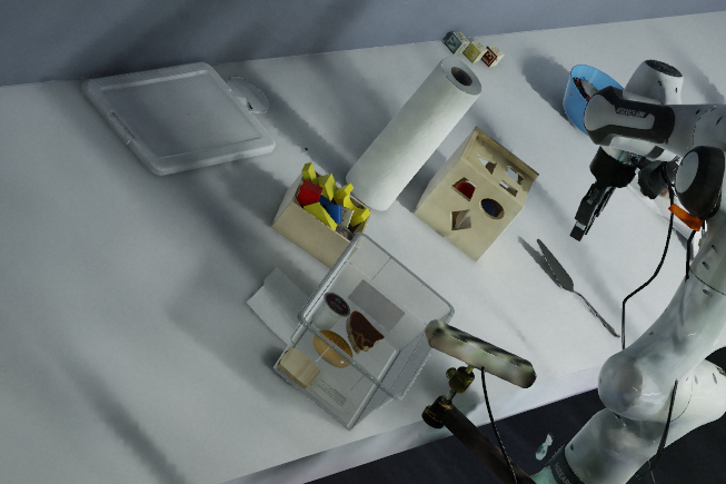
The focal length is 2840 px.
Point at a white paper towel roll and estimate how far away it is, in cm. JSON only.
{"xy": [417, 144], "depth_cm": 474.0}
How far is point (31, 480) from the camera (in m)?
3.759
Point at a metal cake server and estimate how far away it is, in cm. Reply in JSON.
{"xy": [553, 262], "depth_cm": 506.0}
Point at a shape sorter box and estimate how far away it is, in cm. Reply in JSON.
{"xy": [444, 196], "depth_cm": 486.3}
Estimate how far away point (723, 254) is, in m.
4.335
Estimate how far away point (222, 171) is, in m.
4.595
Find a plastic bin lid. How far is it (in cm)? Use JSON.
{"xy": [196, 142], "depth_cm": 458.4}
